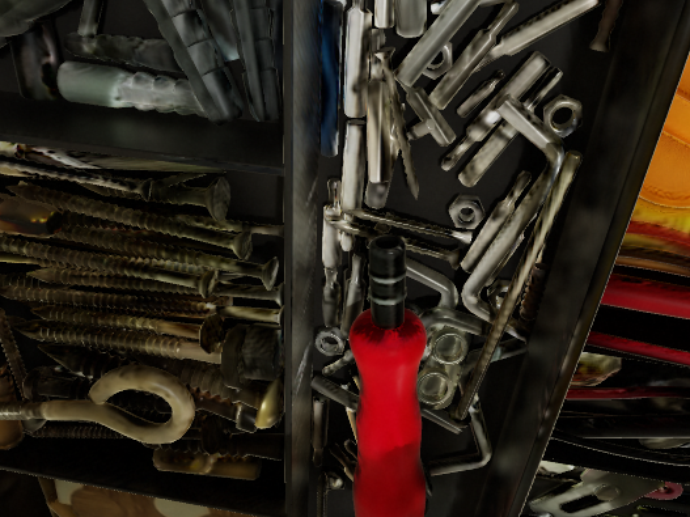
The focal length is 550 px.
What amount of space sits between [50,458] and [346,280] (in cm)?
10.4

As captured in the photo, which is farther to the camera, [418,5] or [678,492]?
[678,492]

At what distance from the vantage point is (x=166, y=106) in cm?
11.2

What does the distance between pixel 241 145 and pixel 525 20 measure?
5.6 centimetres

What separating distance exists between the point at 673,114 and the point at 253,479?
138 mm

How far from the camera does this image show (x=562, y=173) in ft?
0.309

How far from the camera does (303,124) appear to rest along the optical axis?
10.0 centimetres

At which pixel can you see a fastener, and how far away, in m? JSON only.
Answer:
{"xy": [245, 343], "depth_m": 0.126}

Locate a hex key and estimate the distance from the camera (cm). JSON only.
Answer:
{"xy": [549, 139], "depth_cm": 10.0}

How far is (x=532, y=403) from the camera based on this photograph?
11.9cm

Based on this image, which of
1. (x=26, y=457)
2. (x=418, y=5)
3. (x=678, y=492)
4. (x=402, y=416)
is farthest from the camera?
(x=678, y=492)

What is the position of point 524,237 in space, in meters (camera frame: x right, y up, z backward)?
(0.039, 0.005, -0.118)

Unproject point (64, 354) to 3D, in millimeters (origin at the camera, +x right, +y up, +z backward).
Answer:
(-69, -24, -142)

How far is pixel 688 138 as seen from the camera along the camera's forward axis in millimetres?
117

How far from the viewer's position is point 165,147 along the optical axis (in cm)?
10.2

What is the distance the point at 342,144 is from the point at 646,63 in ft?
0.190

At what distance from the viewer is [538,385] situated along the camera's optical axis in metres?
0.116

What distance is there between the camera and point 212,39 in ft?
0.336

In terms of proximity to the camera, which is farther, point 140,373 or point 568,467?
point 568,467
